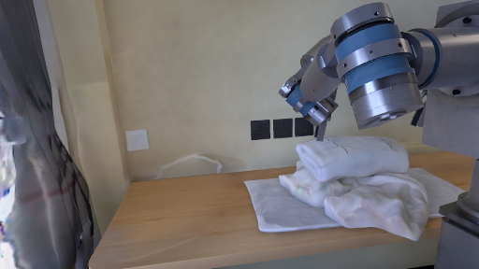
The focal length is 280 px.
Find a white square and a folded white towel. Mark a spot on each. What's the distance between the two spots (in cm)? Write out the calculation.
White square: at (132, 139), depth: about 117.7 cm
Folded white towel: at (352, 154), depth: about 93.8 cm
Difference across the image: about 82.9 cm
Depth difference = 117.7 - 93.8 = 23.9 cm
Distance = sqrt(difference across the image^2 + depth difference^2) = sqrt(82.9^2 + 23.9^2) = 86.3 cm
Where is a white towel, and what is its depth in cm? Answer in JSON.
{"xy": [268, 206], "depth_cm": 94.8}
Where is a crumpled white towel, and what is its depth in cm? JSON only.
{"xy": [378, 205], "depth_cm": 83.3}
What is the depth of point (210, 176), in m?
1.25
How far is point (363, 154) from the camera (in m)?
0.95
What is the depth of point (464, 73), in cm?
41.7
